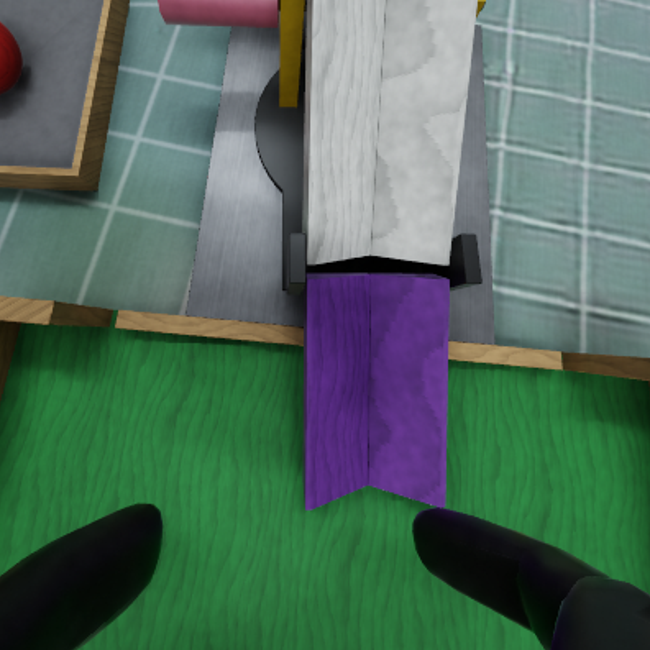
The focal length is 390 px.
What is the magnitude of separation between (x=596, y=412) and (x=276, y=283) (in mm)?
156

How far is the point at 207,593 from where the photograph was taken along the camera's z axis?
7.14 inches

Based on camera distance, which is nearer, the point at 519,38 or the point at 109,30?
the point at 109,30

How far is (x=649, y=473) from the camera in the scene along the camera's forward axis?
204 millimetres

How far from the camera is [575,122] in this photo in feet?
0.675

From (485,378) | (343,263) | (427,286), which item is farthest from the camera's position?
(485,378)

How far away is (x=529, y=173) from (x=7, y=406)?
27.5 cm

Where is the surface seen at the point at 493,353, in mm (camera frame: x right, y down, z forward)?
(74, 7, 189)

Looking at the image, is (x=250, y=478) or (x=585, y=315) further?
(x=585, y=315)

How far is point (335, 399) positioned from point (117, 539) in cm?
8.6

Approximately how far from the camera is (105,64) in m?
0.161

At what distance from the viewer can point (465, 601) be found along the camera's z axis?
194mm

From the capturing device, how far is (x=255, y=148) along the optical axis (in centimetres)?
17.5

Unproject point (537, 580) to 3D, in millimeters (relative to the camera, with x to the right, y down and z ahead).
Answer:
(36, 41, 85)

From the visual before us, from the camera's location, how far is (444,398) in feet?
0.534

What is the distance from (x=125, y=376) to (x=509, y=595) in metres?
0.151

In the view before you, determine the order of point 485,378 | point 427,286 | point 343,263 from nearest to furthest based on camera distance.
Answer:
point 427,286 → point 343,263 → point 485,378

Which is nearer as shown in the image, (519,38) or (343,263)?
(343,263)

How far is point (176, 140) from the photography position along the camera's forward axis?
179 millimetres

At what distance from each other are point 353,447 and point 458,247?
0.090 meters

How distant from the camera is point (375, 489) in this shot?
0.621ft

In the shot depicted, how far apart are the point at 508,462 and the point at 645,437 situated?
0.065 metres

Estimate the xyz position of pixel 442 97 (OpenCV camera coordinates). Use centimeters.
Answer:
(4.1, -8.1, 12.2)
